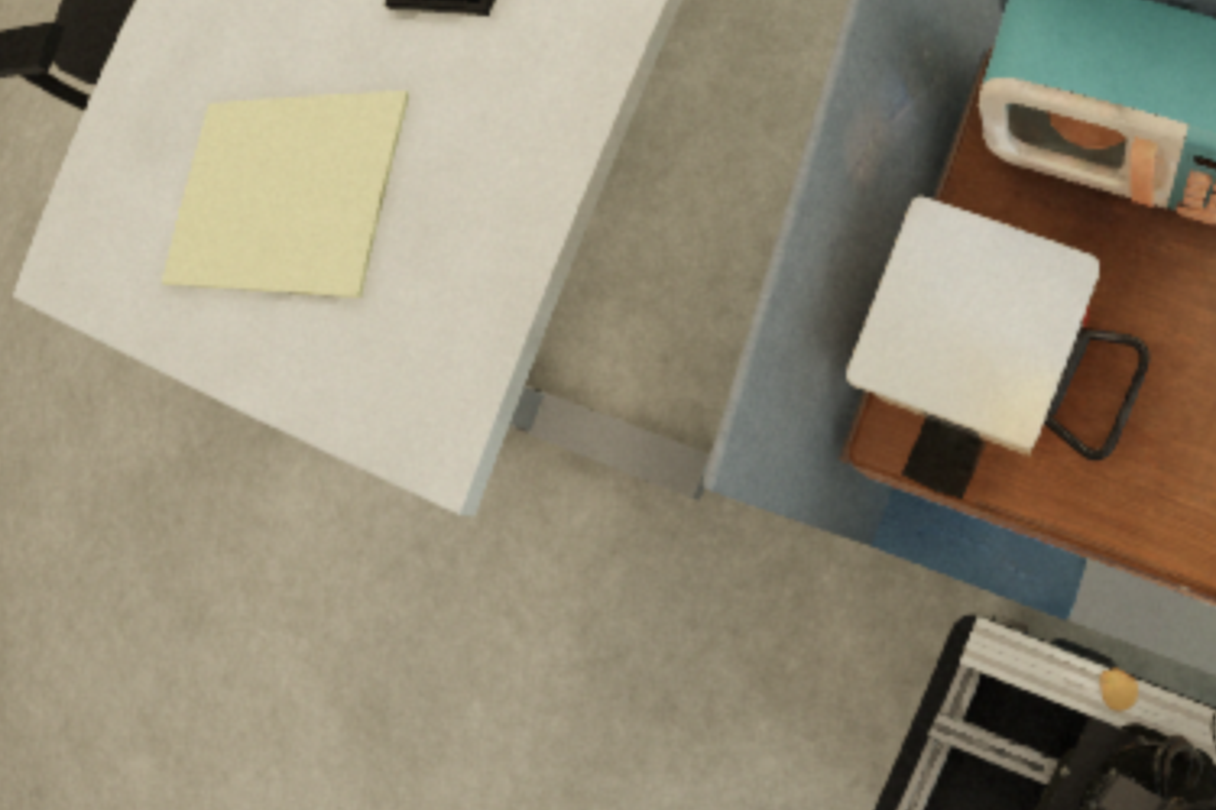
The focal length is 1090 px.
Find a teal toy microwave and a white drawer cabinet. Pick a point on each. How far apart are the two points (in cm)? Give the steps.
Teal toy microwave: pixel (1149, 105), depth ≈ 69.1 cm
White drawer cabinet: pixel (951, 354), depth ≈ 76.4 cm
Offset across the image ≈ 21.8 cm
Depth offset = 76.4 - 69.1 = 7.3 cm
Straight-line distance = sqrt(offset across the image^2 + depth offset^2) = sqrt(21.8^2 + 7.3^2) = 23.0 cm
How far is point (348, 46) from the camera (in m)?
1.044
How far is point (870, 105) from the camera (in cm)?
82.4
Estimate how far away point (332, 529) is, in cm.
182.0
